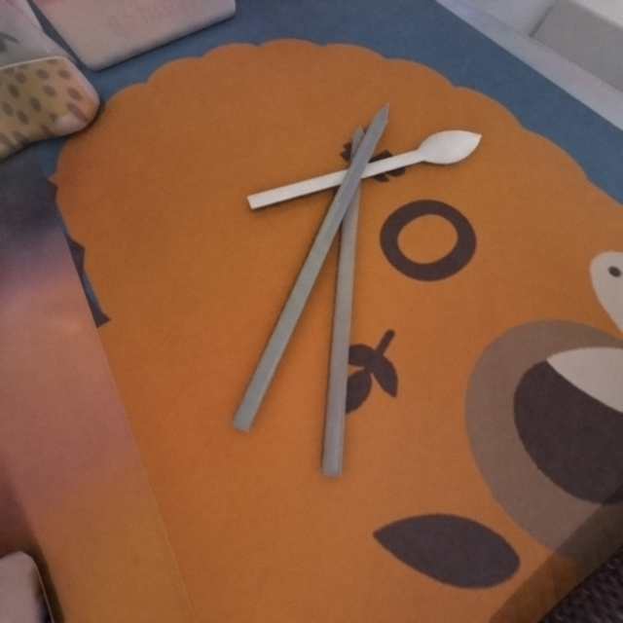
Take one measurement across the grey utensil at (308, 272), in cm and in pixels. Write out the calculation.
Physical size: about 19.9 cm
Endpoints: (239, 428), (383, 107)
Apparent size = sqrt((383 - 239)^2 + (428 - 107)^2) = 352 px
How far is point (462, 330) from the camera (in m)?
0.09
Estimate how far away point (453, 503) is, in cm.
7.6
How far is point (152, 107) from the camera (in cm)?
13.6
